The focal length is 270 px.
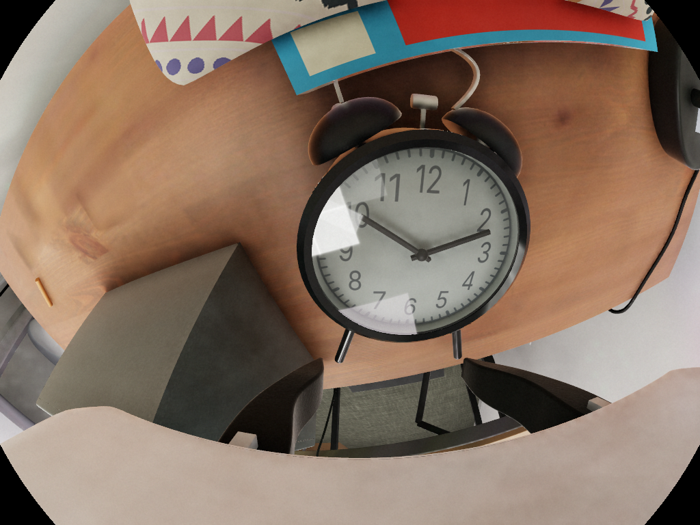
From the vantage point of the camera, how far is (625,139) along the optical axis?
101 mm

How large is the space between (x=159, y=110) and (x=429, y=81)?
0.14m

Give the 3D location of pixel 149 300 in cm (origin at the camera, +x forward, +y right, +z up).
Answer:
(13.5, -12.4, -2.3)

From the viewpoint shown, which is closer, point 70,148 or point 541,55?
point 541,55

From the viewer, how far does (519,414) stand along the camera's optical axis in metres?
0.09

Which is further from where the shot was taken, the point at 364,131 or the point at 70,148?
the point at 70,148

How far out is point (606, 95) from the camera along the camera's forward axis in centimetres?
8.8

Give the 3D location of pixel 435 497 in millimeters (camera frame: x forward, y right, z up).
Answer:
(29, 13, -36)

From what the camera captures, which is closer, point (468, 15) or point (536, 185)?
point (468, 15)

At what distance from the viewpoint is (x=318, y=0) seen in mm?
52

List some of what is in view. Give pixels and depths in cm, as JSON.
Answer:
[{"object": "black alarm clock", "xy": [422, 214], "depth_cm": 9.1}]

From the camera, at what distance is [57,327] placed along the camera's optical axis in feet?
0.81

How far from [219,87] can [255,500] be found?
0.15 metres

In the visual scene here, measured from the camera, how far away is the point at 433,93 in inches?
4.13

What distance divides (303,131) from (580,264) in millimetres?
223

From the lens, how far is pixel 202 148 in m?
0.12

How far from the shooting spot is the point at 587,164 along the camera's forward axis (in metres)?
0.12

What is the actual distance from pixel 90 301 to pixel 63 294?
0.06 m
